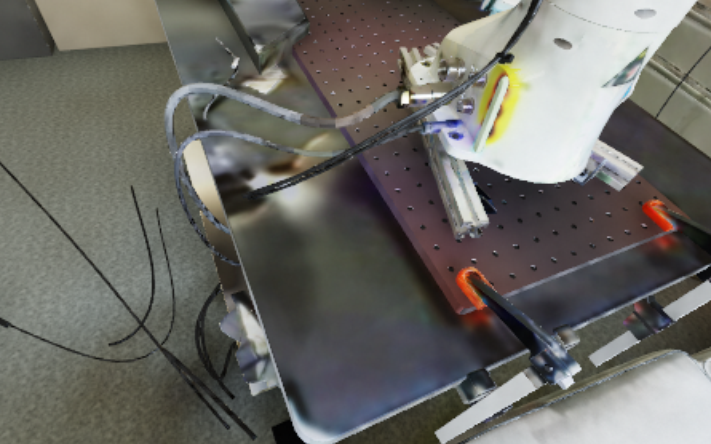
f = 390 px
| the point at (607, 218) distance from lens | 429mm |
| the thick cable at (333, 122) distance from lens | 405mm |
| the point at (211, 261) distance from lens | 1168mm |
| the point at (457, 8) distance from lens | 742mm |
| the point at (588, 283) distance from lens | 387mm |
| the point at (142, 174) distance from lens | 1338mm |
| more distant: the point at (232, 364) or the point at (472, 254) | the point at (232, 364) |
